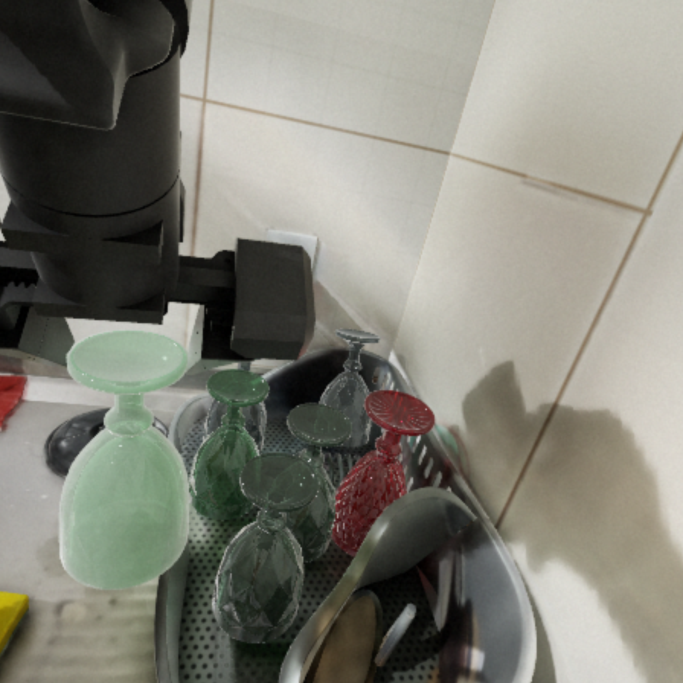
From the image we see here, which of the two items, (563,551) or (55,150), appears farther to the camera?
(563,551)

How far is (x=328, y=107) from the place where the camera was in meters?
0.581

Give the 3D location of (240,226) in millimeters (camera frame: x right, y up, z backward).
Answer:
(-137, 155, -632)

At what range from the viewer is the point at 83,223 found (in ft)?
0.494

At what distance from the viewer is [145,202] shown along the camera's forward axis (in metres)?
0.155

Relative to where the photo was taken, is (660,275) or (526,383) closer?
(660,275)

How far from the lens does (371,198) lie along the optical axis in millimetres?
643

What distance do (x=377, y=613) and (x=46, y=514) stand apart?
35.3 cm

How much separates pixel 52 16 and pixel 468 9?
1.980 ft

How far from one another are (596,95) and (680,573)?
343 millimetres

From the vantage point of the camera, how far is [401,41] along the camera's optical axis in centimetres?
56.1

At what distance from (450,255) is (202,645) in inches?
19.10

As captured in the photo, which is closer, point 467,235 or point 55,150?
point 55,150

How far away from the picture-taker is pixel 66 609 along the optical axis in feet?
1.359

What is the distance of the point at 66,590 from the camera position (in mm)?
428

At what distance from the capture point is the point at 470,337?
1.725 feet

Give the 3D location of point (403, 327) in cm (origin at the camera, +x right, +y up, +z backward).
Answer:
(9.4, 2.3, -72.4)
